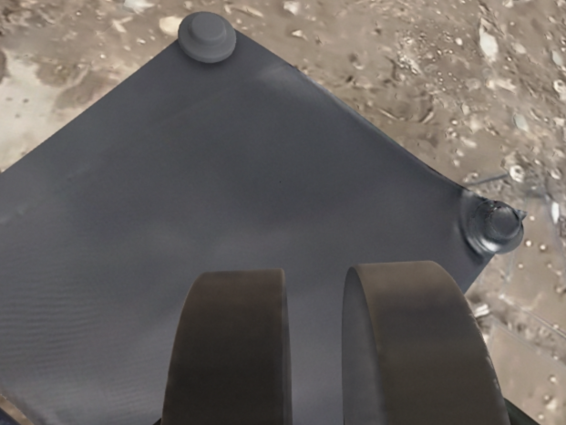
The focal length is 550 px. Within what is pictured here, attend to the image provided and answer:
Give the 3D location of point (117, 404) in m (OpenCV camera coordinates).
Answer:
(-0.089, 0.103, 0.301)

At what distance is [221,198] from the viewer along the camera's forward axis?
37.0cm

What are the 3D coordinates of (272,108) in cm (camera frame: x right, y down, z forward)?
(-0.7, -7.1, 38.7)

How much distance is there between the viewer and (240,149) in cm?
38.0

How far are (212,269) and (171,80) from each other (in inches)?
5.02

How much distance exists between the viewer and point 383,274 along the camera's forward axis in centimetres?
10.3

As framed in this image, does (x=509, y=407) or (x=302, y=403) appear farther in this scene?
(x=302, y=403)

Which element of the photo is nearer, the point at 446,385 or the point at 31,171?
the point at 446,385

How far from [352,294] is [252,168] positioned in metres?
0.27

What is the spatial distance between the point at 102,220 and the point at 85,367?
3.45 inches

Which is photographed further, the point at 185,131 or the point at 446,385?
the point at 185,131

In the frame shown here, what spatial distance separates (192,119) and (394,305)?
12.01 inches

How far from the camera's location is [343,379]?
0.510 ft

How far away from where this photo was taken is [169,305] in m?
0.34

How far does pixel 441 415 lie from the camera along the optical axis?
0.246ft

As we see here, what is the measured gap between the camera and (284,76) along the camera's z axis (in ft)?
1.27

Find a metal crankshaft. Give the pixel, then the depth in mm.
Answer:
(398, 404), 76 mm

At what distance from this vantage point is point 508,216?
0.35 metres
